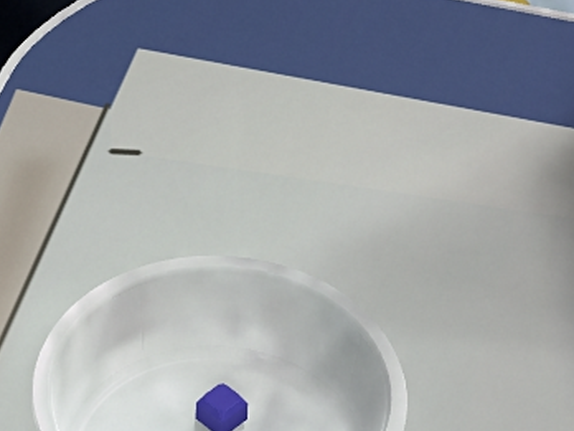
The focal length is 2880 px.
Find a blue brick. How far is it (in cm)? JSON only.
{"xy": [220, 412], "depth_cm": 62.9}
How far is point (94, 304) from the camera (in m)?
0.630
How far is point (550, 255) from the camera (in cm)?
64.4
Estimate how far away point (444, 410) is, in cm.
61.1
